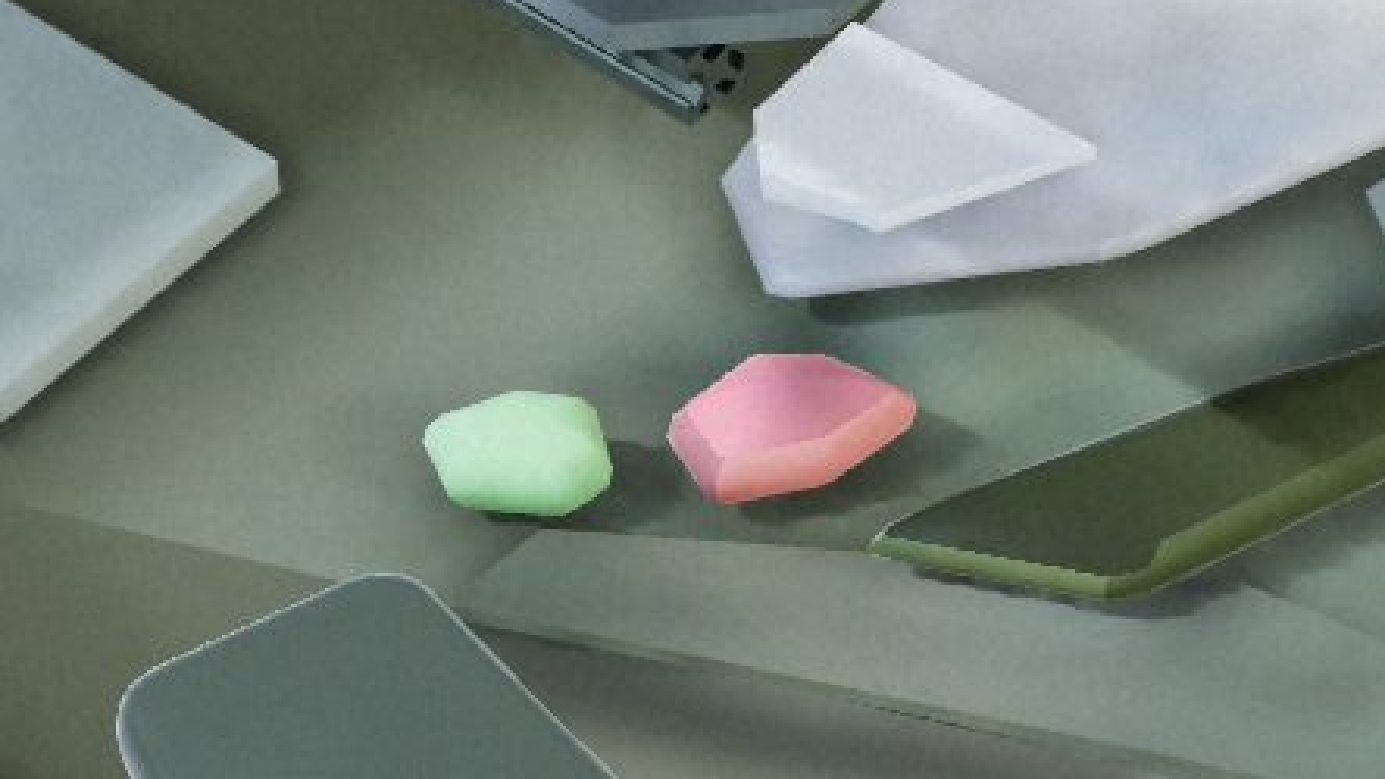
[request] Across, is the reddish faceted block seen at column 811, row 402 bigger than 0.25 feet?
[reply] No.
[request] how far is it the green faceted block seen at column 514, row 433 to the long board seen at column 1317, row 711
In feet, please. Just the number.
[reply] 0.7
[request] I need the width of the green faceted block seen at column 514, row 433. In feet, please. Just the number.
[reply] 0.1
